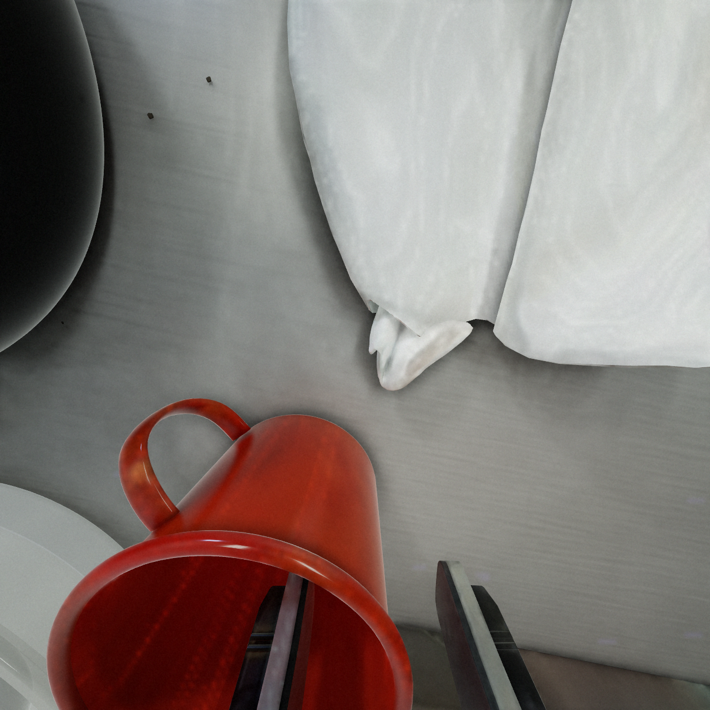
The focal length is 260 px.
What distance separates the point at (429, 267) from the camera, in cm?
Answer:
10.1
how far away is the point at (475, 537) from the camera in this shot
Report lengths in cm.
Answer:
14.9
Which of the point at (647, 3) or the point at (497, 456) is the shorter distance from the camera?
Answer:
point at (647, 3)
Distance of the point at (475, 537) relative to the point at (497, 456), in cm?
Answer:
5.1
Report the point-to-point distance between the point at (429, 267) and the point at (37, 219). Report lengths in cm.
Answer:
13.1
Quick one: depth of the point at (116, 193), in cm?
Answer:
11.8
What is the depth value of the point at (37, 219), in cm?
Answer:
8.5
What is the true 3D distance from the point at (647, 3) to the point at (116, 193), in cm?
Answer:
19.6
